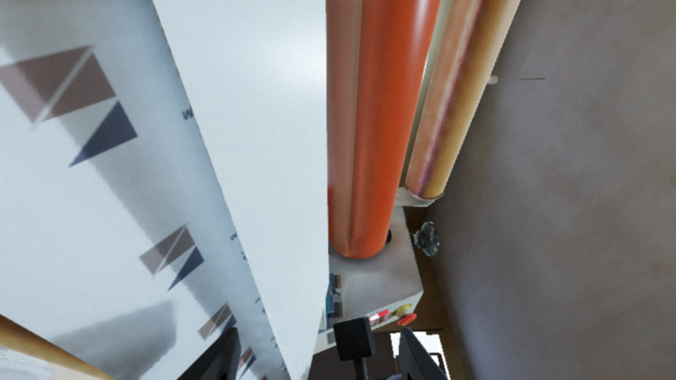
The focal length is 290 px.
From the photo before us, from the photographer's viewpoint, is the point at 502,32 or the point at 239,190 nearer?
the point at 239,190

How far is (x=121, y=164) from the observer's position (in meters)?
0.075

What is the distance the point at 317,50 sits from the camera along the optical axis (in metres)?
0.141

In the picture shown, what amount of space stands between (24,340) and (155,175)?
0.419 feet

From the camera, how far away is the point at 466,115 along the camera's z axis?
48.8 cm

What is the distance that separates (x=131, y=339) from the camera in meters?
0.099

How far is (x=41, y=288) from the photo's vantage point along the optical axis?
0.071m

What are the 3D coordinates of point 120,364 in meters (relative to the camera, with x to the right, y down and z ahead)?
(-0.074, 0.060, 0.100)

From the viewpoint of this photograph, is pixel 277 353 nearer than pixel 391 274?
Yes

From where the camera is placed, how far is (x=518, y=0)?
14.59 inches

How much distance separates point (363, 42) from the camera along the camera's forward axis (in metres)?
0.275

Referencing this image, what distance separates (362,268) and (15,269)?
53.8cm

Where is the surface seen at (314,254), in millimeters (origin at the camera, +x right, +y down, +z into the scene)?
(-18, 49, 222)

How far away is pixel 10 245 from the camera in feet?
0.204

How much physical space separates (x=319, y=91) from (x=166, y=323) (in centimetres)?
12.6

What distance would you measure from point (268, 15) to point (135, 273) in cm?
8.8

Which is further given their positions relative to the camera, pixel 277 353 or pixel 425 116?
pixel 425 116
